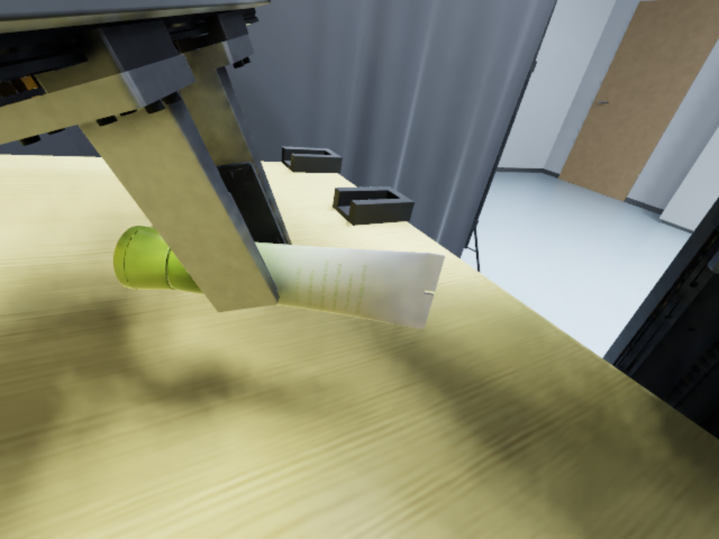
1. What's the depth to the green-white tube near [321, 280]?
13.3 cm
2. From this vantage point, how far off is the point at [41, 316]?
19.1 cm
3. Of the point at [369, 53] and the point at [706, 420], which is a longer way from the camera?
The point at [369, 53]
